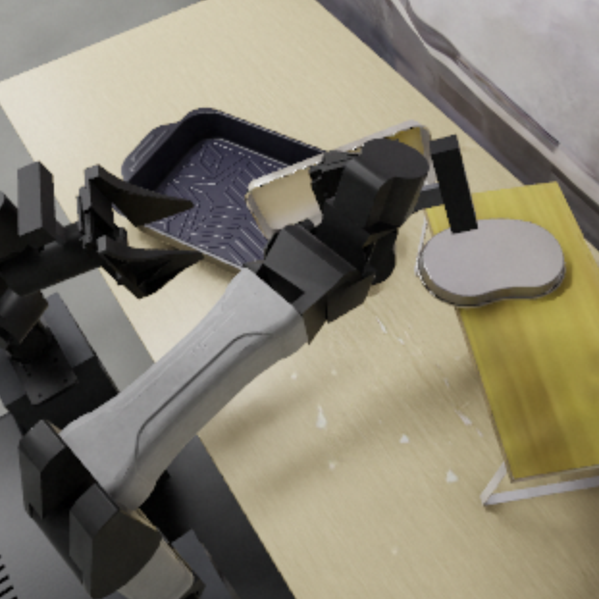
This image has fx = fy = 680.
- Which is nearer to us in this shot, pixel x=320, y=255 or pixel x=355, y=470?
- pixel x=320, y=255
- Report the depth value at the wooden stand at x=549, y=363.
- 82.1 centimeters
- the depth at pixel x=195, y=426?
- 51.3 centimeters
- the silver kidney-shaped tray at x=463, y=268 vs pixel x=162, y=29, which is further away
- pixel x=162, y=29
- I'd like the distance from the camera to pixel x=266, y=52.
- 139.2 centimeters
